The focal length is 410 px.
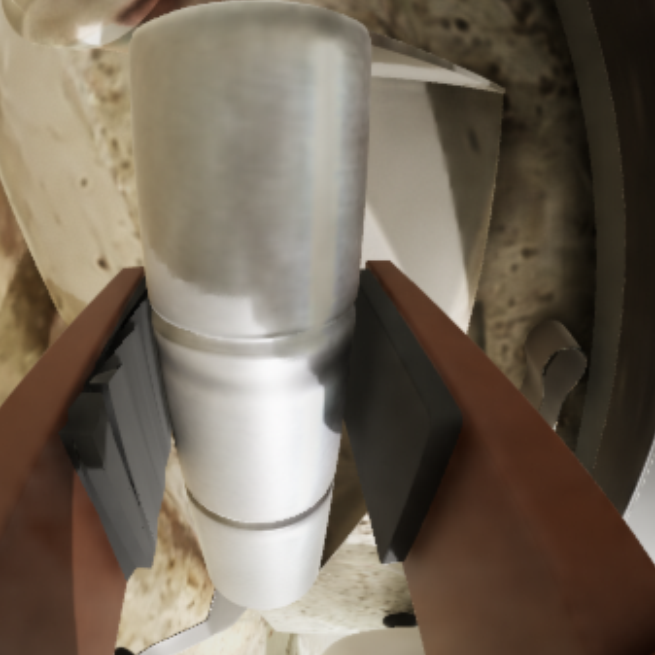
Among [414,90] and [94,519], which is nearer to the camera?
[94,519]

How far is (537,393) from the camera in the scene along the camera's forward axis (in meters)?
0.168

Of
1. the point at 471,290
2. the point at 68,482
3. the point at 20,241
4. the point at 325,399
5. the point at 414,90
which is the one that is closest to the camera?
the point at 68,482

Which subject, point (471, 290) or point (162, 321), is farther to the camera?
point (471, 290)

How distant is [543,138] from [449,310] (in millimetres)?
79

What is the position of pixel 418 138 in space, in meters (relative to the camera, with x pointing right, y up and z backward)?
(0.033, 0.064, -0.128)

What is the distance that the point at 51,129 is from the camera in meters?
0.145

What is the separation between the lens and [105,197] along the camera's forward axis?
0.161 m

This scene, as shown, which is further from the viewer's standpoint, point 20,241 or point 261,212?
point 20,241

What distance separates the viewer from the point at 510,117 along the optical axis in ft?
0.434

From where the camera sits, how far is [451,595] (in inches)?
1.25

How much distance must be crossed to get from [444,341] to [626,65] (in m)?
0.073

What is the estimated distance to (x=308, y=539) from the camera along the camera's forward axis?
0.216ft

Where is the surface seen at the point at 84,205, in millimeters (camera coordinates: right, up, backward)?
(-113, 59, -163)

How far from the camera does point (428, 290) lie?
0.506 ft

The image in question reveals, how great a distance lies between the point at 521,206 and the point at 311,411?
14.0 cm

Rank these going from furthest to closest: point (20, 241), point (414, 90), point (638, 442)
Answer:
point (20, 241)
point (414, 90)
point (638, 442)

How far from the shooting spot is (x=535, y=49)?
4.63 inches

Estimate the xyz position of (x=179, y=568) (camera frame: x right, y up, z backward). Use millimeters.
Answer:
(-108, -189, -264)

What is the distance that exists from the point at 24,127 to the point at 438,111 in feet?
0.618

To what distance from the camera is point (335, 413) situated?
0.054 m

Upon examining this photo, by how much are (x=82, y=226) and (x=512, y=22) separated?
0.209 m

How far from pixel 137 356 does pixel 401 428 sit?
0.101 feet
